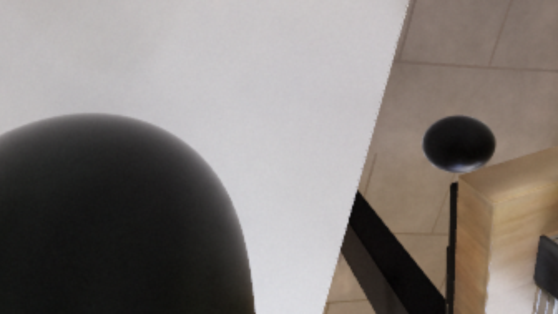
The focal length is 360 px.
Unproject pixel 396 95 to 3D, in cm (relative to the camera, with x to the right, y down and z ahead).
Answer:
(35.3, -19.6, 111.5)

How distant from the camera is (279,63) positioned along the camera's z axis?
205 millimetres

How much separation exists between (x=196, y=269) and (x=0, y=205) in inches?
1.64

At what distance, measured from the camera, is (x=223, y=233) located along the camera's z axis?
3.97 inches

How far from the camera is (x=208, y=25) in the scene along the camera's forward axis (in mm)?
185

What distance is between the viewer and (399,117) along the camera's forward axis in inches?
45.48

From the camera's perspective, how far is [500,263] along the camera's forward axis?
0.238m

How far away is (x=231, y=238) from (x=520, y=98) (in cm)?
141.6

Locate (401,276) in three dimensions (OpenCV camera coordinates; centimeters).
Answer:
(15.0, 14.4, 48.7)

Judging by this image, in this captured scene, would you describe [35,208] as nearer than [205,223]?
Yes

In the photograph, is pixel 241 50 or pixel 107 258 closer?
pixel 107 258

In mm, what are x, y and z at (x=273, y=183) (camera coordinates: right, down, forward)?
(-5, 15, 243)

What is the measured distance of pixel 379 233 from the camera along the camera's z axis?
0.554 m

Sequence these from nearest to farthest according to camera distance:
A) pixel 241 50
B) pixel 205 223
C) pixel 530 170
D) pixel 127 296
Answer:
1. pixel 127 296
2. pixel 205 223
3. pixel 241 50
4. pixel 530 170

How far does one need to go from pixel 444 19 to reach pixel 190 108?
1052mm

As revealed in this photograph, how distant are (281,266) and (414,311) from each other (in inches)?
9.57

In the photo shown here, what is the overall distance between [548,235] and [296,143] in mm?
161

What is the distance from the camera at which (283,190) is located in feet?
0.811

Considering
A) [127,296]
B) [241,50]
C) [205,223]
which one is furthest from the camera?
[241,50]

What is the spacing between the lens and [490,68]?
1155 mm

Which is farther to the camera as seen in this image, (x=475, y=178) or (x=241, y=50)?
(x=475, y=178)

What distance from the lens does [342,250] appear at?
67.0 centimetres

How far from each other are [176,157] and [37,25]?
12.2 centimetres
